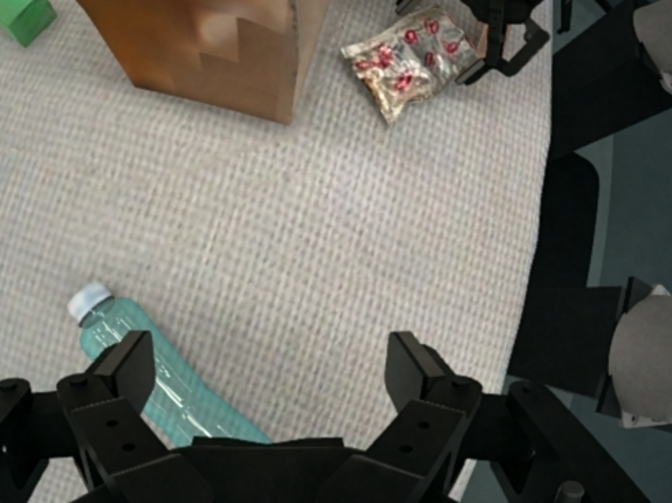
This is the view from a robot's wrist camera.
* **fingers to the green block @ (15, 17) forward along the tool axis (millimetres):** 240
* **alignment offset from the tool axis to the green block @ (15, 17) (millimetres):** 254 to the left, 228 up
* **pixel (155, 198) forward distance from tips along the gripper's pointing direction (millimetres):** 246
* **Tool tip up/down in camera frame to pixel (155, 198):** up
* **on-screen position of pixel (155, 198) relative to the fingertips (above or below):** above
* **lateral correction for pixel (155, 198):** left
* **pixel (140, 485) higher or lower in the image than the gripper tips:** lower
